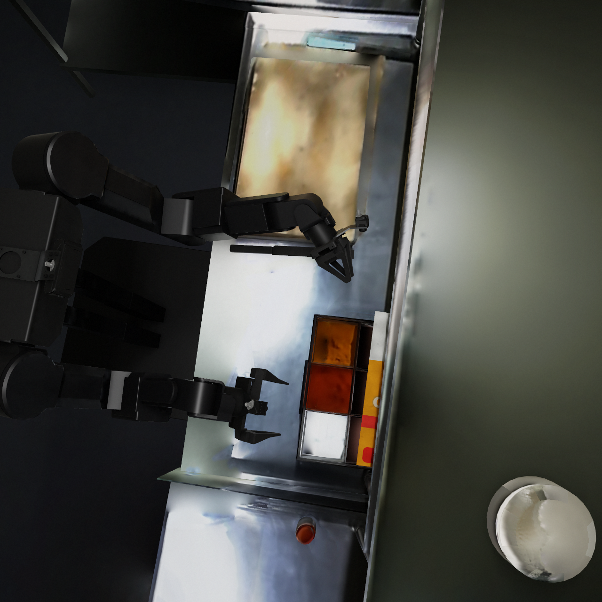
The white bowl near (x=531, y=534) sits 57 centimeters from the camera.
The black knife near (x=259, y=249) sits 145 centimeters from the camera.
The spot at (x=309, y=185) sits 144 centimeters from the camera.
